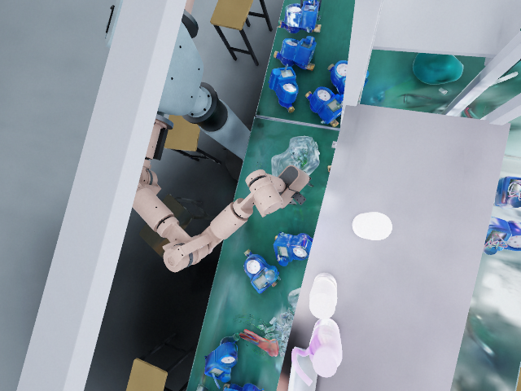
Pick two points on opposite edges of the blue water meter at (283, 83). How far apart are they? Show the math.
True size ≈ 19.1 cm
Endpoints: (277, 68), (293, 109)
Size in the image = sqrt((293 - 277)^2 + (109 - 68)^2) = 44 px
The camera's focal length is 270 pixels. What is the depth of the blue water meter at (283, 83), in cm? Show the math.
Depth = focal length * true size / size in the image = 270 * 19.1 / 44 = 117.2 cm
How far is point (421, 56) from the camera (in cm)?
112.5
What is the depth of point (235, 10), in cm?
178.2
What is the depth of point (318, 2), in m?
1.201
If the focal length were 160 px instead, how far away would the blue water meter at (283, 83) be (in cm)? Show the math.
Depth = focal length * true size / size in the image = 160 * 19.1 / 44 = 69.5 cm
